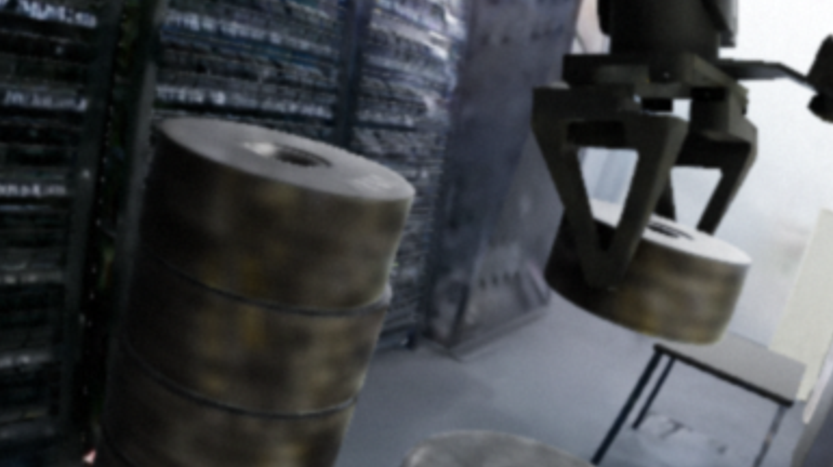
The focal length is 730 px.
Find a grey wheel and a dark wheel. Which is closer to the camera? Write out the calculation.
Grey wheel: at (691, 282), depth ≈ 27.9 cm
Dark wheel: at (202, 362), depth ≈ 23.0 cm
Depths: 23.0 < 27.9
Closer: dark wheel
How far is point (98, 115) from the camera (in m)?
1.172
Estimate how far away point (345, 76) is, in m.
1.751
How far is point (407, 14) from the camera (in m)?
1.941
